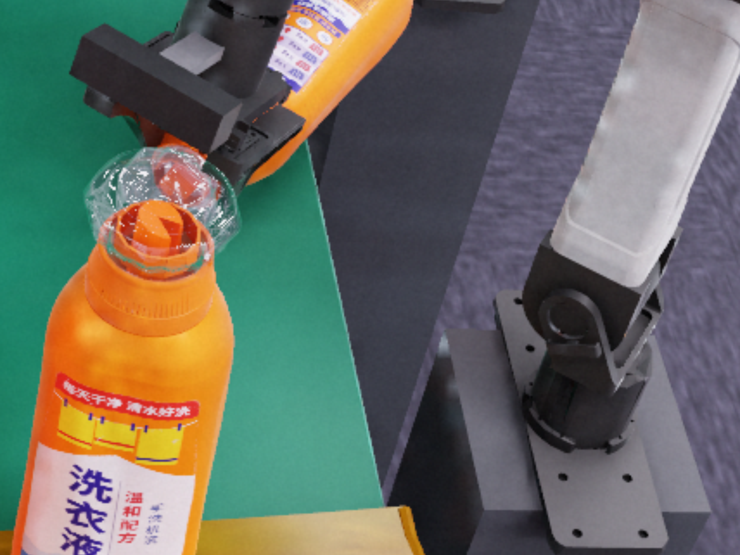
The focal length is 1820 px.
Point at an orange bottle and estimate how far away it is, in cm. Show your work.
Pixel: (114, 540)
Opposite edges: (31, 439), (210, 468)
Apparent size = √((210 - 31)² + (468 - 439)²) = 181 px
Actual size ≈ 8.4 cm
Distance = focal length · actual size / apparent size = 1820 · 8.4 / 181 = 84.5 cm
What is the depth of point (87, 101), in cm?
104.9
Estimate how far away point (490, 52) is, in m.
1.463
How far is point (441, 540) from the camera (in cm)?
113.2
